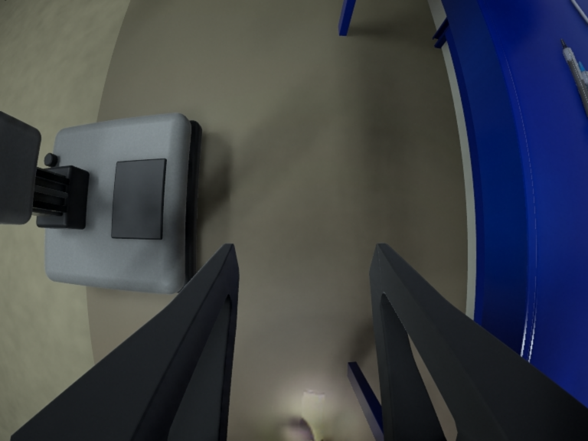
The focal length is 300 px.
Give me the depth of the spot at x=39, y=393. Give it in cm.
81 cm

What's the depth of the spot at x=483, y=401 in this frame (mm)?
31 mm

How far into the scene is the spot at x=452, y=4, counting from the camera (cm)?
24 cm

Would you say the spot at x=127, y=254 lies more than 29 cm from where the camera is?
yep

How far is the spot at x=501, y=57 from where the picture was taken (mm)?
185 mm

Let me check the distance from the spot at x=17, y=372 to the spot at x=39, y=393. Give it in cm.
15 cm

